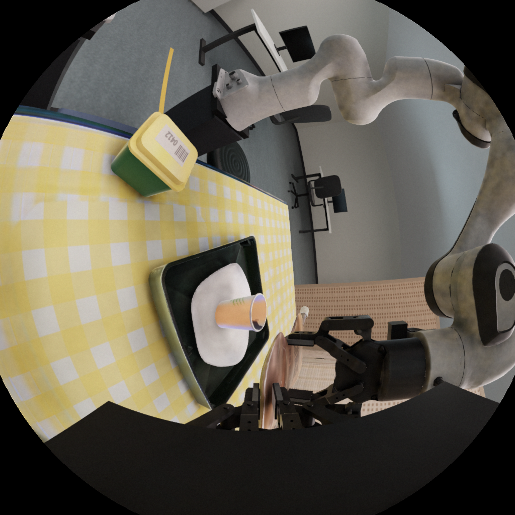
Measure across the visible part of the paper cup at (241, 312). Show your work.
Real span ~ 5.8 cm
Endpoints: (241, 297), (241, 329)
Span in pixels = 329 - 297 = 32 px
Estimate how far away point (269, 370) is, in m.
0.161
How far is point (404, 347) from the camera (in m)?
0.150
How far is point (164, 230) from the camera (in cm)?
25.7
